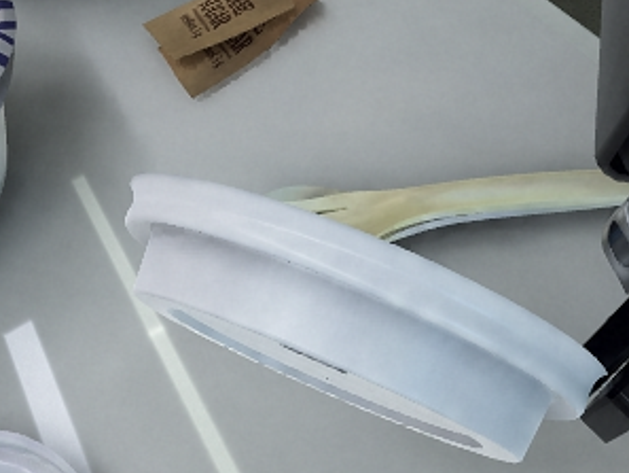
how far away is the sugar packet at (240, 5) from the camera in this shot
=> 400 millimeters
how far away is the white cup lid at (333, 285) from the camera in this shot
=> 150 millimeters
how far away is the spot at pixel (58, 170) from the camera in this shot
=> 379 millimeters
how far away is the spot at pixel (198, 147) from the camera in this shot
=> 369 millimeters
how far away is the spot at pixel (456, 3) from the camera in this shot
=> 386 millimeters
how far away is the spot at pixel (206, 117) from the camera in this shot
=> 378 millimeters
